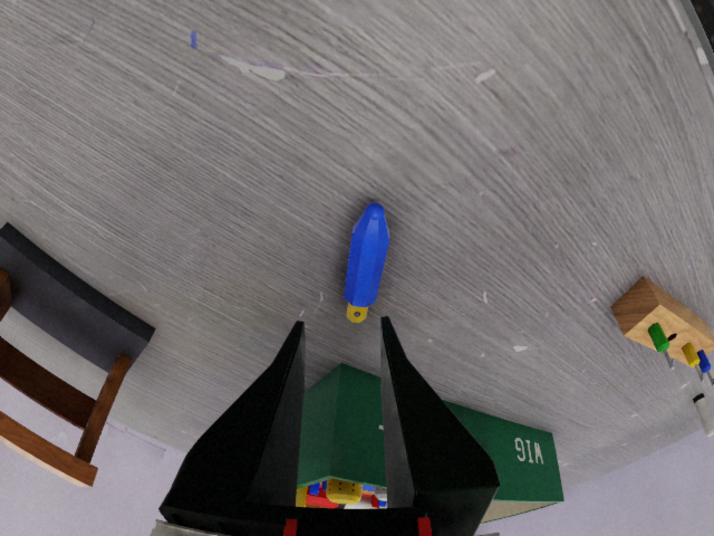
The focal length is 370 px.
gap fingertips the blue tapered cylinder located at x=363, y=260: 4.2 cm
jaw alignment to the green cylindrical peg located at x=661, y=338: Right: 19.1 cm, then down: 1.9 cm
finger alignment to the spot at x=293, y=264: Left: 2.9 cm, then up: 1.1 cm
